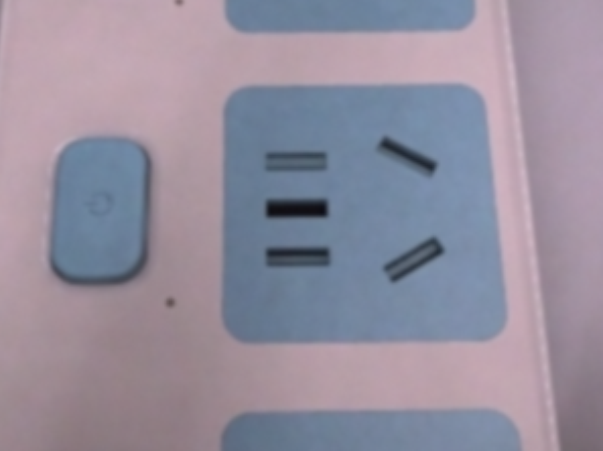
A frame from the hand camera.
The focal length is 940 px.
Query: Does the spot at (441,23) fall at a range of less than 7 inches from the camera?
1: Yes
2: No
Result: 1
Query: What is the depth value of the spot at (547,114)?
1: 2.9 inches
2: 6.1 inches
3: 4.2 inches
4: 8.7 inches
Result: 2
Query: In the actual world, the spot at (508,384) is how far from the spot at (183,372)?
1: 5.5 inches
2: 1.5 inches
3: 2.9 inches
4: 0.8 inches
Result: 2
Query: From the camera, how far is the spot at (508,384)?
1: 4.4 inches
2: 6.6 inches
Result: 1
